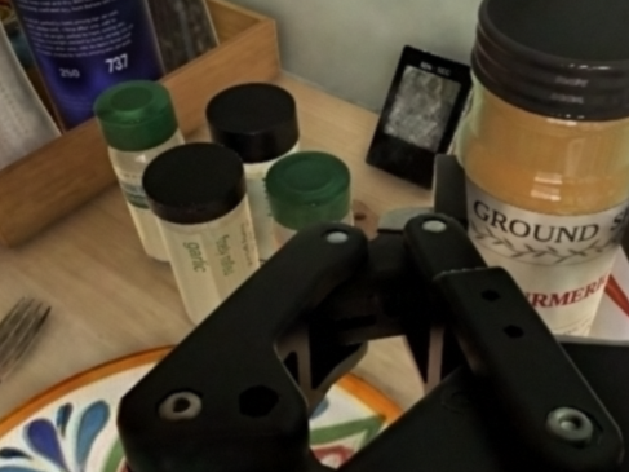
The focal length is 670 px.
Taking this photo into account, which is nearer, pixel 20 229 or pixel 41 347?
pixel 41 347

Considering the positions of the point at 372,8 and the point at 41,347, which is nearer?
the point at 41,347

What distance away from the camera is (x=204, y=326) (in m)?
0.10

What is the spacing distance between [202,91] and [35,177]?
0.465ft

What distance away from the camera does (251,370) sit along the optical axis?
0.302 feet

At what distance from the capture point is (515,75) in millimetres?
129

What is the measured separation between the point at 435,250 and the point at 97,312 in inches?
13.26

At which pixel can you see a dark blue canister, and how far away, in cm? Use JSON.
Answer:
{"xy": [82, 16], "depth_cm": 44.0}

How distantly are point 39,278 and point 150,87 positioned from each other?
151mm

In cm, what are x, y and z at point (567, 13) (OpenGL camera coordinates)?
(5.3, 4.7, -13.5)

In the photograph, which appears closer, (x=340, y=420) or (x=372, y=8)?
(x=340, y=420)

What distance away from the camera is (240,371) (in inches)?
3.62

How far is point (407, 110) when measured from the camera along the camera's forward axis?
0.46 meters

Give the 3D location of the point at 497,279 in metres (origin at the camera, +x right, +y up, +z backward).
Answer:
(0.028, -0.007, -0.101)

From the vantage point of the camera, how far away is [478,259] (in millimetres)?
114

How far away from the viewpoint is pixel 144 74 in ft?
1.61

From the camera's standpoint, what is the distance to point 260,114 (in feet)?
1.19

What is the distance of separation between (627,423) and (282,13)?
52.5 centimetres
